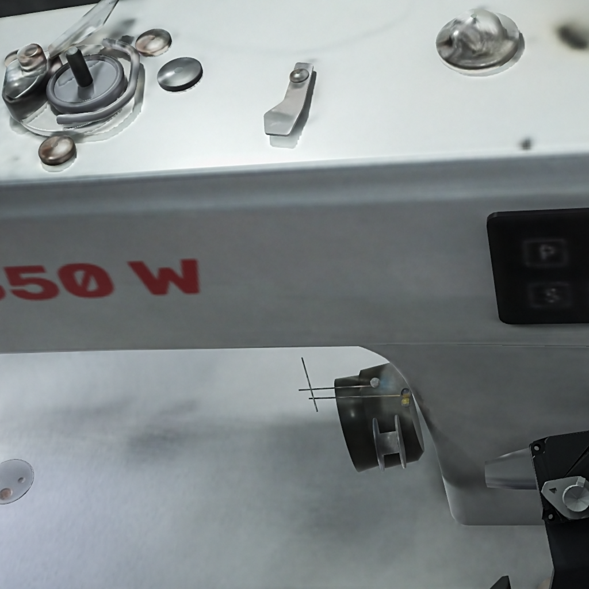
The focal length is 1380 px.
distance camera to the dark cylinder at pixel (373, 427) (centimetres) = 50.5
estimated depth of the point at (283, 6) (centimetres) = 48.6
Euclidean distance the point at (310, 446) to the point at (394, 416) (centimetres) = 12.4
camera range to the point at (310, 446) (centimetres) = 63.3
